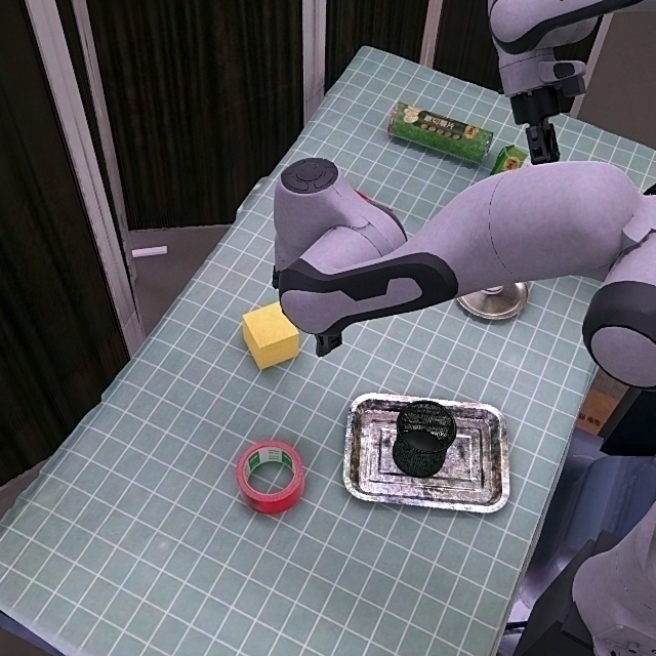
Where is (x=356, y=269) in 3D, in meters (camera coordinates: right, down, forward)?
(0.030, -0.063, 0.875)

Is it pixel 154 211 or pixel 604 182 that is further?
pixel 154 211

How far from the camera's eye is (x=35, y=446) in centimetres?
177.2

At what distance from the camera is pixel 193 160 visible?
2.032m

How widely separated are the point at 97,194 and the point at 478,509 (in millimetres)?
814

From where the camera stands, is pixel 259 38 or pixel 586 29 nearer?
pixel 586 29

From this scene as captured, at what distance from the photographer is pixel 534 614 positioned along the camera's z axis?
56.73 inches

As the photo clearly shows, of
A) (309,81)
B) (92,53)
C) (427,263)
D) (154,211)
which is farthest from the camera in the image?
(154,211)

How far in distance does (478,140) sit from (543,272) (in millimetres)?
934

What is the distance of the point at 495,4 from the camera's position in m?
1.198

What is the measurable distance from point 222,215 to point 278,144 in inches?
11.37

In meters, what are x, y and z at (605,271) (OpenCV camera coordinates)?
(0.254, -0.052, 0.751)

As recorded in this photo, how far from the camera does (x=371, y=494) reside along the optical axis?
1.251m

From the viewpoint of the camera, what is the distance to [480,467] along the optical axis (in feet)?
4.256

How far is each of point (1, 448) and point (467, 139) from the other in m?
1.143

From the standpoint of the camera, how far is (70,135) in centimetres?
125.3

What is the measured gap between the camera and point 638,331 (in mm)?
656
